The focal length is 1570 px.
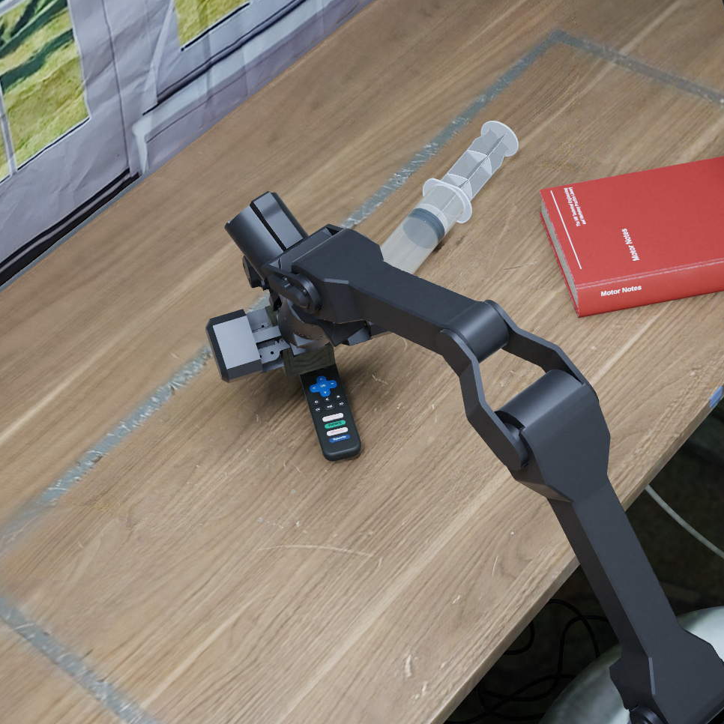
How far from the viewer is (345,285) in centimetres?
128.8

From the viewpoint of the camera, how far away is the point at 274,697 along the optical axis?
4.625 feet

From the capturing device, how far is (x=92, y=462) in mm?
1610

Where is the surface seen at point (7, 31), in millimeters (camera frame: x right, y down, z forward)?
(-360, -336, 1595)

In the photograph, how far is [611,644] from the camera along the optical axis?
2397 mm

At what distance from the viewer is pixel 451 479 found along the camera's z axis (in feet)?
5.110

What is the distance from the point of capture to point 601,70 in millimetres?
1967

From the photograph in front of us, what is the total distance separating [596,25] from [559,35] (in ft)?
0.169

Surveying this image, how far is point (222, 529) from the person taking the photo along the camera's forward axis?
1.539 meters

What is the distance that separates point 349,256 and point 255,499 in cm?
35.0

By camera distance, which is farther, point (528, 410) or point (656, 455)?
point (656, 455)

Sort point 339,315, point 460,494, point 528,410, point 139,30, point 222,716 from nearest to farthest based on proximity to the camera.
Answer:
point 528,410 → point 339,315 → point 222,716 → point 460,494 → point 139,30

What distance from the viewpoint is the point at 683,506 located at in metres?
2.558

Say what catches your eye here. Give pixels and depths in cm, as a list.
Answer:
- red book [607, 264]: 168.7 cm
- black tv remote [336, 411]: 160.4 cm
- clear syringe [436, 216]: 174.6 cm

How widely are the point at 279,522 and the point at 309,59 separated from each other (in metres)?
0.735

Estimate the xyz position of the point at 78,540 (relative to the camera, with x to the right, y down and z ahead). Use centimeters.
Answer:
(-27.9, 17.6, 154.4)

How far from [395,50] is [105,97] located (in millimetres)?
431

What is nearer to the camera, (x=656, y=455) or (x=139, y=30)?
(x=656, y=455)
